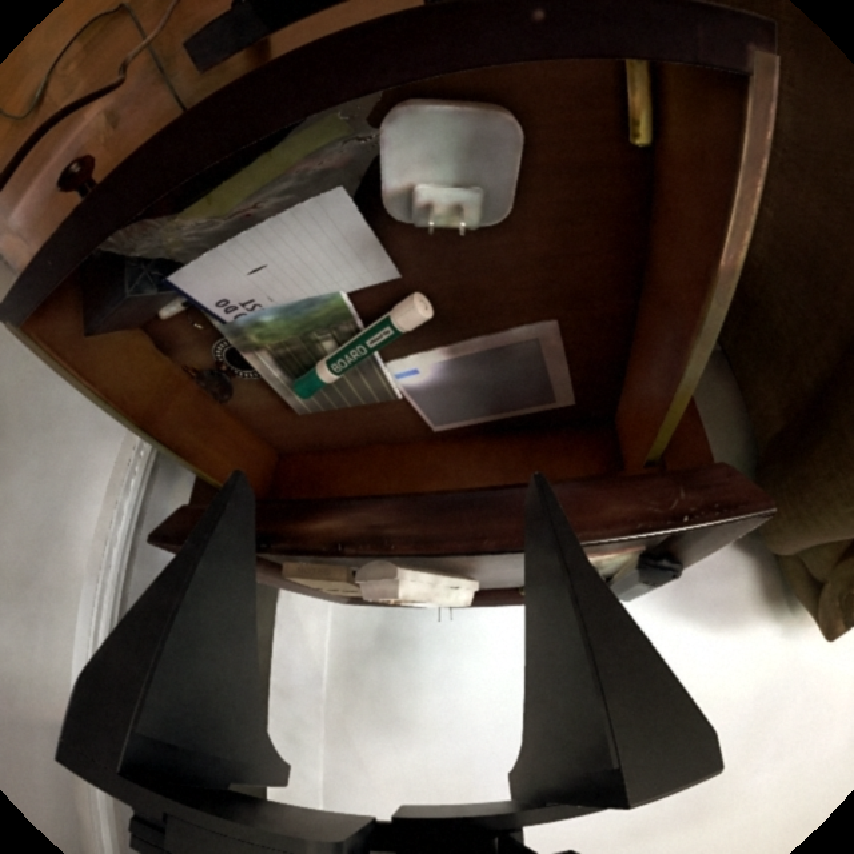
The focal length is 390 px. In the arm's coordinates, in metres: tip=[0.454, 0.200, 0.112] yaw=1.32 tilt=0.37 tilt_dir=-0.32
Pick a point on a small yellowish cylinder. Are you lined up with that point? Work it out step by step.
Small yellowish cylinder: at (637, 102)
Going straight down, the gripper lands at: (412, 209)
Gap right in the image ≈ 0.094 m
Gap up in the image ≈ 0.073 m
Image right, in the arm's axes = (cos(yaw), sin(yaw)) = (cos(1.32), sin(1.32)) = (0.248, 0.969)
Image up, in the arm's axes = (-sin(yaw), cos(yaw)) = (-0.969, 0.248)
Move = gap right * image right + gap up * image up = 0.094 * (0.248, 0.969) + 0.073 * (-0.969, 0.248) = (-0.047, 0.109) m
New position = tip + move = (0.454, 0.200) + (-0.047, 0.109) = (0.407, 0.309) m
Distance to move = sqrt((-0.047)^2 + 0.109^2) = 0.119 m
Lined up (within 0.02 m)? 0.119 >= 0.02, so no
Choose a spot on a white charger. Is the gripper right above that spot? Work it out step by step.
White charger: at (433, 146)
Going straight down, the gripper lands at: (412, 209)
Gap right in the image ≈ 0.010 m
Gap up in the image ≈ 0.041 m
Image right, in the arm's axes = (cos(yaw), sin(yaw)) = (cos(1.32), sin(1.32)) = (0.248, 0.969)
Image up, in the arm's axes = (-sin(yaw), cos(yaw)) = (-0.969, 0.248)
Move = gap right * image right + gap up * image up = 0.010 * (0.248, 0.969) + 0.041 * (-0.969, 0.248) = (-0.037, 0.020) m
New position = tip + move = (0.454, 0.200) + (-0.037, 0.020) = (0.417, 0.220) m
Distance to move = sqrt((-0.037)^2 + 0.020^2) = 0.042 m
Lined up (within 0.02 m)? 0.042 >= 0.02, so no
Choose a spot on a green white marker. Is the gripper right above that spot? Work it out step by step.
Green white marker: at (379, 332)
Going straight down, the gripper lands at: (412, 209)
Gap right in the image ≈ -0.021 m
Gap up in the image ≈ -0.072 m
Image right, in the arm's axes = (cos(yaw), sin(yaw)) = (cos(1.32), sin(1.32)) = (0.248, 0.969)
Image up, in the arm's axes = (-sin(yaw), cos(yaw)) = (-0.969, 0.248)
Move = gap right * image right + gap up * image up = -0.021 * (0.248, 0.969) + (-0.072) * (-0.969, 0.248) = (0.065, -0.038) m
New position = tip + move = (0.454, 0.200) + (0.065, -0.038) = (0.519, 0.162) m
Distance to move = sqrt(0.065^2 + (-0.038)^2) = 0.075 m
Lined up (within 0.02 m)? 0.075 >= 0.02, so no
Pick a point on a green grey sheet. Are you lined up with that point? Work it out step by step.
Green grey sheet: at (300, 327)
Going straight down, the gripper lands at: (412, 209)
Gap right in the image ≈ -0.075 m
Gap up in the image ≈ -0.079 m
Image right, in the arm's axes = (cos(yaw), sin(yaw)) = (cos(1.32), sin(1.32)) = (0.248, 0.969)
Image up, in the arm's axes = (-sin(yaw), cos(yaw)) = (-0.969, 0.248)
Move = gap right * image right + gap up * image up = -0.075 * (0.248, 0.969) + (-0.079) * (-0.969, 0.248) = (0.058, -0.092) m
New position = tip + move = (0.454, 0.200) + (0.058, -0.092) = (0.512, 0.108) m
Distance to move = sqrt(0.058^2 + (-0.092)^2) = 0.109 m
Lined up (within 0.02 m)? 0.109 >= 0.02, so no
